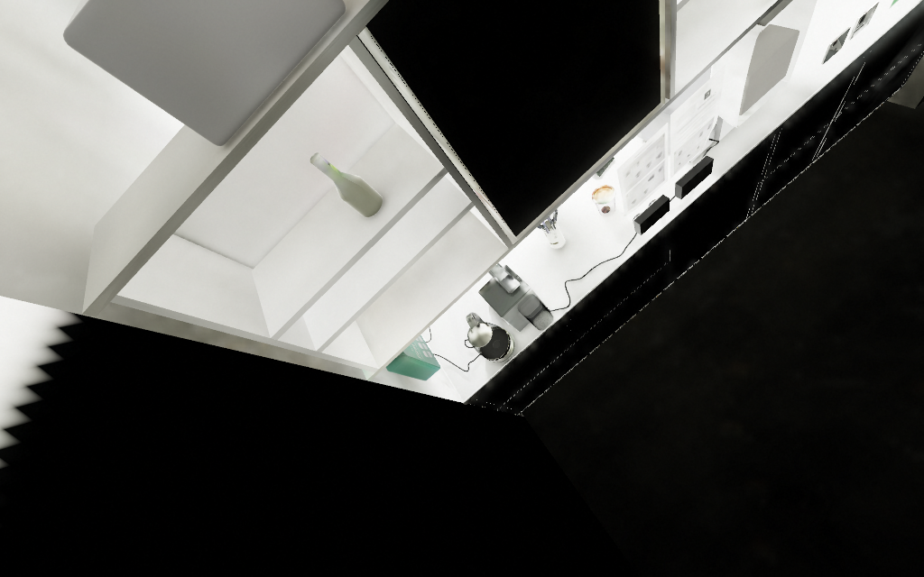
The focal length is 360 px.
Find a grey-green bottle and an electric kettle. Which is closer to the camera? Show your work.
Grey-green bottle: pixel (347, 184), depth ~ 75.2 cm
Electric kettle: pixel (486, 341), depth ~ 150.9 cm
Compare the depths: 75.2 < 150.9
Answer: grey-green bottle
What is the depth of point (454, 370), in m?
1.791
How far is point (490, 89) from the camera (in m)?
0.726
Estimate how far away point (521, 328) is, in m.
1.679
